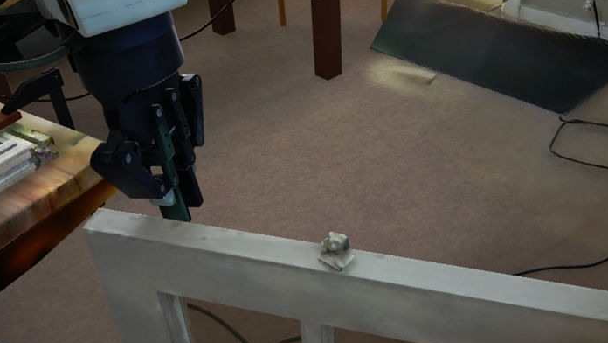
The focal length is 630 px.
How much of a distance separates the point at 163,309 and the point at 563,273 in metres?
1.511

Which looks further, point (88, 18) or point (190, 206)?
point (190, 206)

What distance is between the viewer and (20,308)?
1769 mm

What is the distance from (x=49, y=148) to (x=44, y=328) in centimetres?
109.3

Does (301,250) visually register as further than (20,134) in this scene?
No

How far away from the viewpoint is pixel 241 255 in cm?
43.2

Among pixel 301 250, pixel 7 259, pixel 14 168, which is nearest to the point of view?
pixel 301 250

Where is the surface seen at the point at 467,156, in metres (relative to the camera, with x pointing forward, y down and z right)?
(2.260, -0.054, 0.588)

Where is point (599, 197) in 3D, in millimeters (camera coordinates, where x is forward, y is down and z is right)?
(2015, 83, 948)

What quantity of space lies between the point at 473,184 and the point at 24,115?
5.131ft

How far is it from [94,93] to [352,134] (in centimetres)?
203.8

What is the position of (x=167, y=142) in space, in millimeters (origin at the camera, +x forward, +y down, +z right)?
(463, -21, -100)

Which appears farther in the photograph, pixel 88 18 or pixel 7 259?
pixel 7 259

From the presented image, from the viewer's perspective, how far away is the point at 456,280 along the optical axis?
39.9cm

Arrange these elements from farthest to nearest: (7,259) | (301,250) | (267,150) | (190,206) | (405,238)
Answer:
(267,150) → (405,238) → (7,259) → (190,206) → (301,250)

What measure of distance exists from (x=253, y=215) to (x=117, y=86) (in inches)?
64.85

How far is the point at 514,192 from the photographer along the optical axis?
2.063 metres

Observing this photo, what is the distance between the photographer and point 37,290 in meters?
1.828

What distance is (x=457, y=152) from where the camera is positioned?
228.4 cm

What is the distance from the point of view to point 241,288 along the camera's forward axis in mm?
449

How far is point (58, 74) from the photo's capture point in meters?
0.855

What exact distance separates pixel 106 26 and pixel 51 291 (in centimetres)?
165.3

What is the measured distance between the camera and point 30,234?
2.393ft
